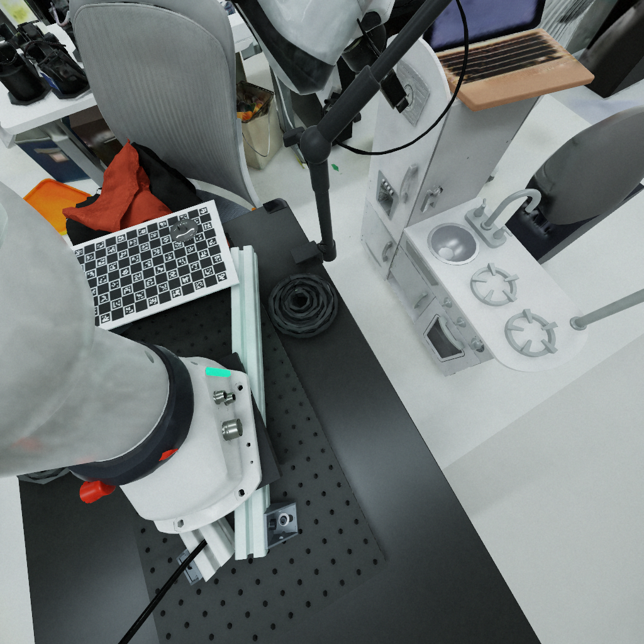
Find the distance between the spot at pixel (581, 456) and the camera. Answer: ~106.4 centimetres
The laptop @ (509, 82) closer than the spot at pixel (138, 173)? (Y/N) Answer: Y
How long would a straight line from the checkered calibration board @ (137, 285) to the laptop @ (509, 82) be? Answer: ~83.4 centimetres
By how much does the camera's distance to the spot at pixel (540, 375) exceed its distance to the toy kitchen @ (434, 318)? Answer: ~19.4 centimetres
